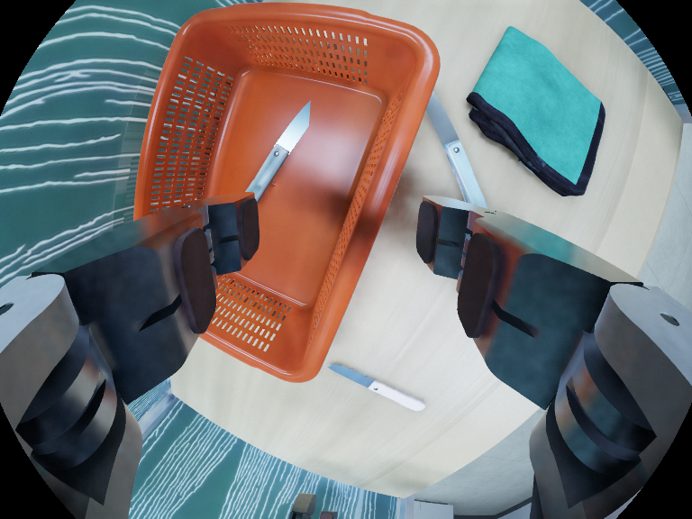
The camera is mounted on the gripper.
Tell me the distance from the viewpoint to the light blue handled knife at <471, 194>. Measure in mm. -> 247 mm
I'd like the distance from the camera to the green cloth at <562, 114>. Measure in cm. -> 17.7 cm
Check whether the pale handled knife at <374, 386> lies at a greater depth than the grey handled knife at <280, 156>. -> yes
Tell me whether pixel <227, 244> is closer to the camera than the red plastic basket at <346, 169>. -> yes
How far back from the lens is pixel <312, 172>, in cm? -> 27.9 cm
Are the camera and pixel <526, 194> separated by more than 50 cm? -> no
